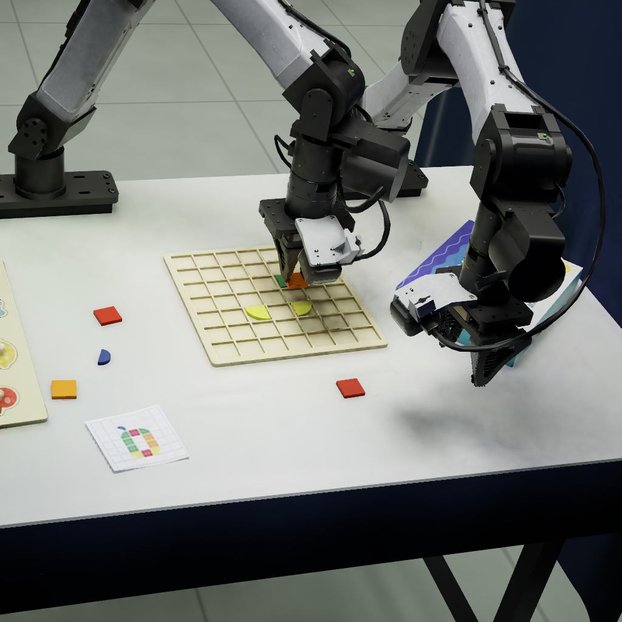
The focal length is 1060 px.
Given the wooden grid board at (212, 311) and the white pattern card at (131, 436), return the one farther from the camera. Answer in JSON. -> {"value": "wooden grid board"}
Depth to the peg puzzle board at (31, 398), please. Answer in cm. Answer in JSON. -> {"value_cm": 111.4}
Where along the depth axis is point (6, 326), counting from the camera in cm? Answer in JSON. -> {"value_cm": 120.0}
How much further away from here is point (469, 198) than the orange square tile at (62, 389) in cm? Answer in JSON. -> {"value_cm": 47.3}
